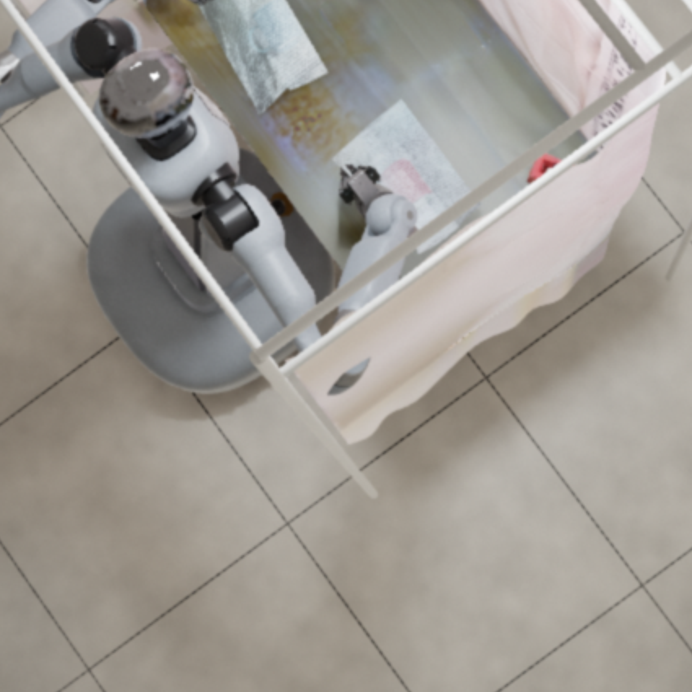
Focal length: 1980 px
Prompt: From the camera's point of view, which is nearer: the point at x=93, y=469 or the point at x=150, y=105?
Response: The point at x=150, y=105.

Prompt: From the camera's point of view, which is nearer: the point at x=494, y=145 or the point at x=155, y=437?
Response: The point at x=494, y=145.

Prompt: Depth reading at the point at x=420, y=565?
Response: 4.97 meters.

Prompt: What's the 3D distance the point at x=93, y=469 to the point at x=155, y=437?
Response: 0.18 meters.

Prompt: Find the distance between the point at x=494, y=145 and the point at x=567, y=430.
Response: 0.94 meters.

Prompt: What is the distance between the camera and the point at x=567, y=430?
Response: 4.99 meters.

